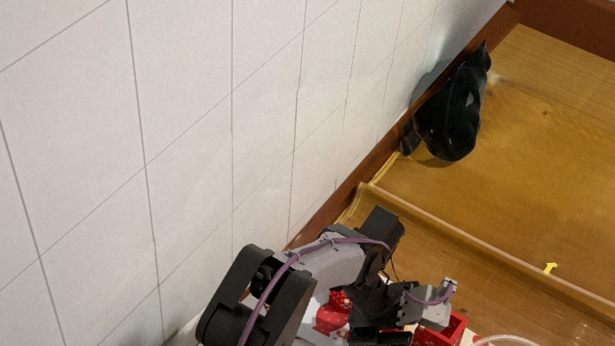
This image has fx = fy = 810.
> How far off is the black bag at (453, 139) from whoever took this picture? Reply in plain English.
I'd estimate 6.8ft.
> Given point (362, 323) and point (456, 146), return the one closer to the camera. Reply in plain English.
Going with point (362, 323).
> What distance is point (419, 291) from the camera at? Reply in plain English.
3.9ft.
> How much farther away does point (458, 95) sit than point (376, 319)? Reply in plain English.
Point (458, 95) sits 3.2ft further back.
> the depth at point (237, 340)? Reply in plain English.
That's 2.9ft.
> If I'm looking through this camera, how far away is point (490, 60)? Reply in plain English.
Depth: 7.6ft.
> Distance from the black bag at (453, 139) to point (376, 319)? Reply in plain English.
They're about 3.2ft apart.
